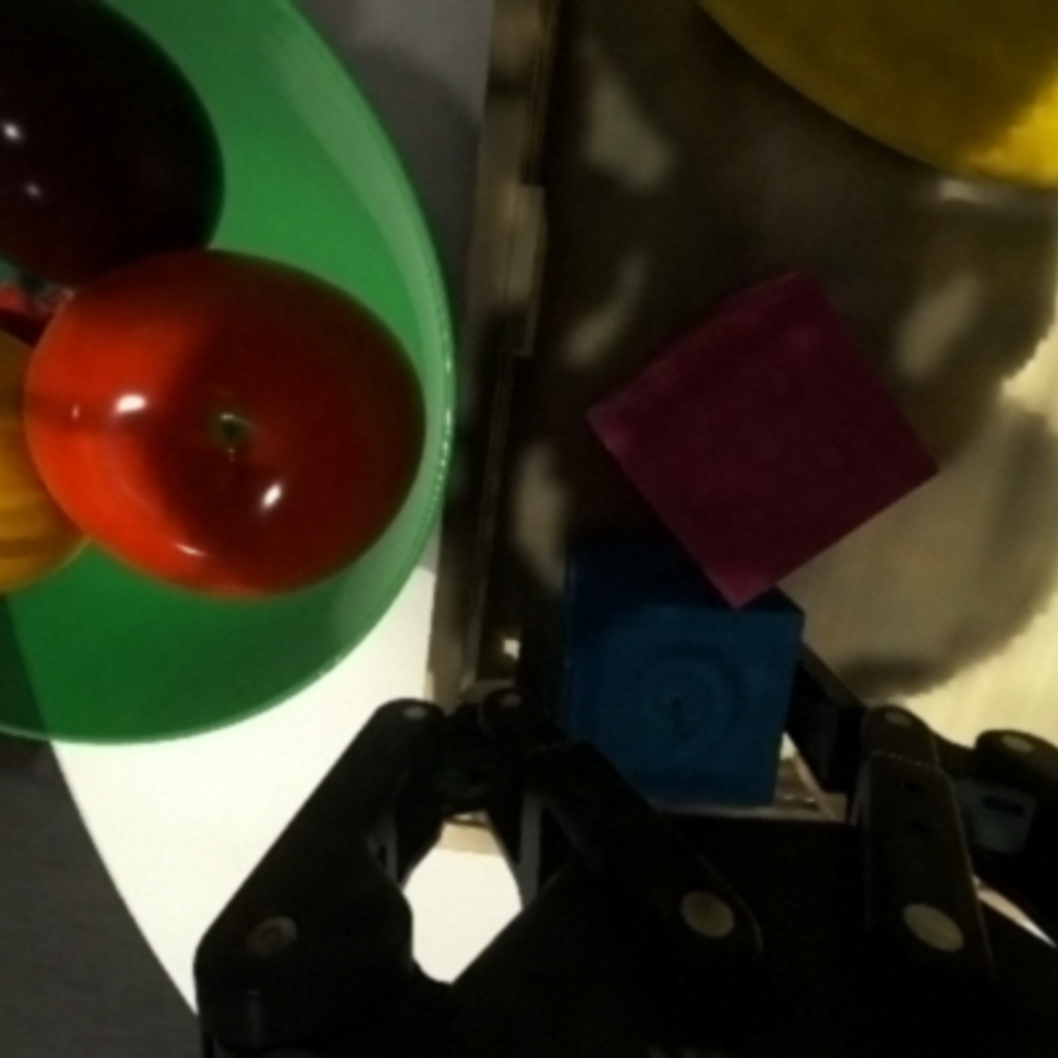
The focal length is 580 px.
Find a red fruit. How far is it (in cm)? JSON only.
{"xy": [236, 363], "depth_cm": 10.2}
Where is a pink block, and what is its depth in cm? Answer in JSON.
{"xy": [757, 458], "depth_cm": 12.9}
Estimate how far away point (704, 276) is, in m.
0.17
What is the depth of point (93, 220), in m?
0.10
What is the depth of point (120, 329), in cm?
9.7
